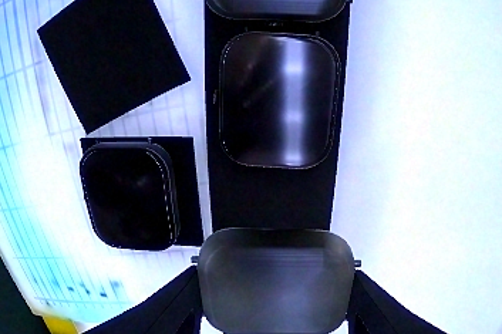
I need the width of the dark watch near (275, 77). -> 43 millimeters.
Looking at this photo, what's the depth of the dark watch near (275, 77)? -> 115 millimeters.
